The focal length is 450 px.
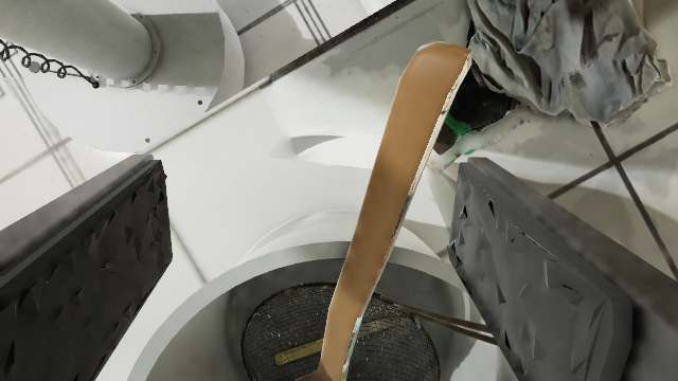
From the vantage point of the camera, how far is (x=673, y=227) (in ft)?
1.97

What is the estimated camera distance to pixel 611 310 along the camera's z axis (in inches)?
1.73

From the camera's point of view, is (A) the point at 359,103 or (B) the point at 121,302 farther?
(A) the point at 359,103

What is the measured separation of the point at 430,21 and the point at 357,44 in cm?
9.9

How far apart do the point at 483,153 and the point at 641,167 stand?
20.9 cm

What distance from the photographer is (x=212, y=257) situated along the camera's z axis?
1.988 feet

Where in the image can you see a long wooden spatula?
(403, 157)

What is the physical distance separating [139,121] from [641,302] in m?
1.21

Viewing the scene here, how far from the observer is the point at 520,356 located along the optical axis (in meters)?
0.06

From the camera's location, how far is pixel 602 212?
600 millimetres

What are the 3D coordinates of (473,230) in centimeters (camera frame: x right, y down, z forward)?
(2.4, 0.7, 8.2)

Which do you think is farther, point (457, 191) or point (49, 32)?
point (49, 32)

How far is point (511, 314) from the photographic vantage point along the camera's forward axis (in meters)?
0.07

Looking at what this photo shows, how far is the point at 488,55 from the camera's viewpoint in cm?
54.0

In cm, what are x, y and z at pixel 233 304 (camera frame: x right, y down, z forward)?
(-14.0, 15.1, 60.0)

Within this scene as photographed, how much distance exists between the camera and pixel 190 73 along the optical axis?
1107 mm

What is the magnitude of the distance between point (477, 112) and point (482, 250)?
20.56 inches

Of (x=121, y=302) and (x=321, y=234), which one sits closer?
(x=121, y=302)
